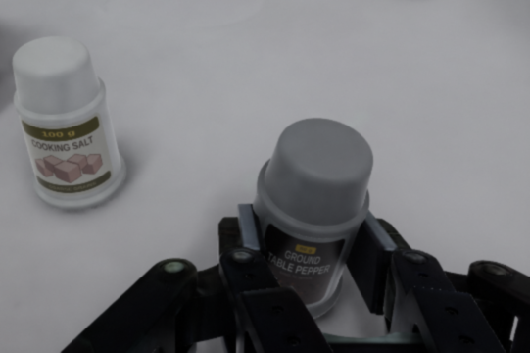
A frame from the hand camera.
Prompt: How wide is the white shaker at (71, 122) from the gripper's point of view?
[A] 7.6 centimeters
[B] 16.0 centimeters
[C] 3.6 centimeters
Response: C

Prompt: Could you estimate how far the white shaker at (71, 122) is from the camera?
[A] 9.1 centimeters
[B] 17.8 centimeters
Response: B

